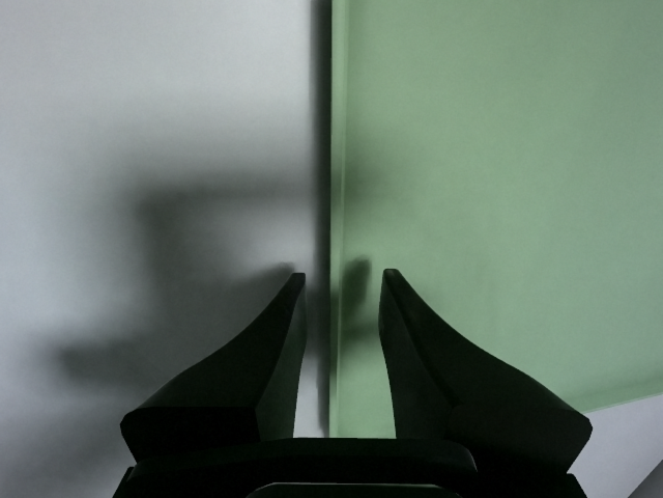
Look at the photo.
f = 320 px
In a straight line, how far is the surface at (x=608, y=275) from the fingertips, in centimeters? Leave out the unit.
15.9

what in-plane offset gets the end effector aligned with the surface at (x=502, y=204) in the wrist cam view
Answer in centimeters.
right by 6.9, up by 2.2

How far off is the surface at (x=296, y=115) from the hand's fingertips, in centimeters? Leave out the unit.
6.4

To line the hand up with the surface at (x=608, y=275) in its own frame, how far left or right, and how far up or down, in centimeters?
right by 14.9, down by 2.6

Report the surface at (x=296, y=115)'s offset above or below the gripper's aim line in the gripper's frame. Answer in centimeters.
up by 6.0

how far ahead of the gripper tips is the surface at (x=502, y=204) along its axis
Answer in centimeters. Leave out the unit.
3.2

